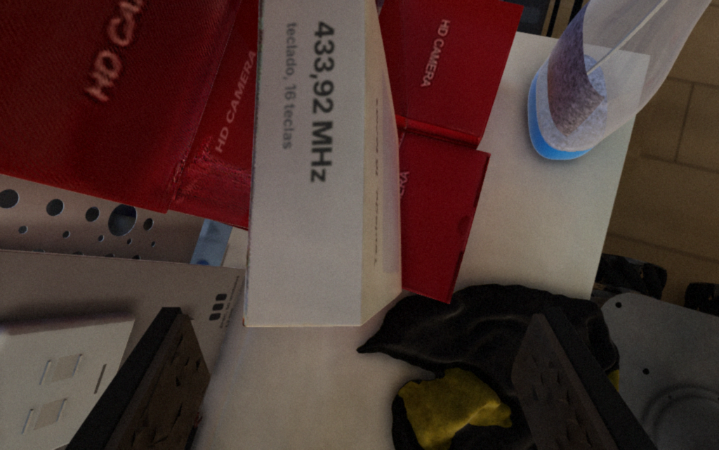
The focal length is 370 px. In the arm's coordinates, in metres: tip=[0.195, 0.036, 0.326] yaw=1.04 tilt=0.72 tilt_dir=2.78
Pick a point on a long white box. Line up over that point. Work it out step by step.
Long white box: at (312, 84)
Where the gripper would land: (401, 290)
Gap right in the image: about -0.018 m
Gap up in the image: about 0.079 m
Image right, in the arm's axes = (cos(yaw), sin(yaw)) = (cos(1.04), sin(1.04)) = (0.506, 0.862)
Image up, in the arm's axes = (-sin(yaw), cos(yaw)) = (-0.862, 0.506)
Move = gap right * image right + gap up * image up = -0.018 * (0.506, 0.862) + 0.079 * (-0.862, 0.506) = (-0.077, 0.024) m
New position = tip + move = (0.195, 0.036) + (-0.077, 0.024) = (0.118, 0.060) m
Distance to move = sqrt((-0.077)^2 + 0.024^2) = 0.081 m
Lined up before moving (within 0.02 m)? 0.081 >= 0.02, so no
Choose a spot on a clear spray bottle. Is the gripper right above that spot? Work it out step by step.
Clear spray bottle: at (649, 40)
Where the gripper would land: (401, 290)
Gap right in the image: about 0.150 m
Gap up in the image: about 0.152 m
Image right, in the arm's axes = (cos(yaw), sin(yaw)) = (cos(1.04), sin(1.04)) = (0.506, 0.862)
Image up, in the arm's axes = (-sin(yaw), cos(yaw)) = (-0.862, 0.506)
Move = gap right * image right + gap up * image up = 0.150 * (0.506, 0.862) + 0.152 * (-0.862, 0.506) = (-0.055, 0.206) m
New position = tip + move = (0.195, 0.036) + (-0.055, 0.206) = (0.140, 0.242) m
Distance to move = sqrt((-0.055)^2 + 0.206^2) = 0.213 m
Lined up (within 0.02 m)? 0.213 >= 0.02, so no
